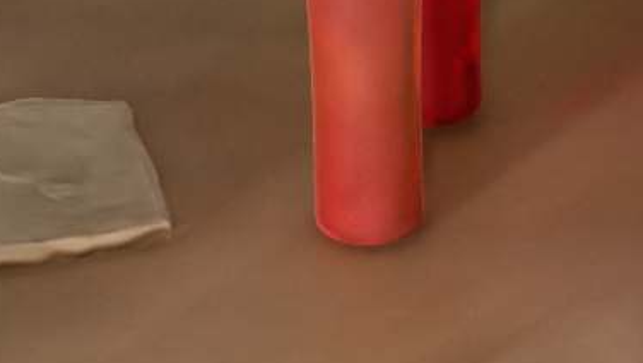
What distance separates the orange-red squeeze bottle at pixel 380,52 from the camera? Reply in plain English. Seen from the camera, the orange-red squeeze bottle at pixel 380,52 lies at a depth of 7.7 feet.
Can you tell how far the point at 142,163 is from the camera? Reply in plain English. The point at 142,163 appears at a camera distance of 8.2 feet.
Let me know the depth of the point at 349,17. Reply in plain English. The z-distance from the camera to the point at 349,17 is 7.7 feet.
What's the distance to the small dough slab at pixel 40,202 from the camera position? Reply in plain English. The small dough slab at pixel 40,202 appears at a camera distance of 8.0 feet.
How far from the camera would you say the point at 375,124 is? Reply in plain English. The range from the camera to the point at 375,124 is 7.8 feet.
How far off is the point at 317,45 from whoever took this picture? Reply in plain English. In this image, the depth of the point at 317,45 is roughly 7.8 feet.
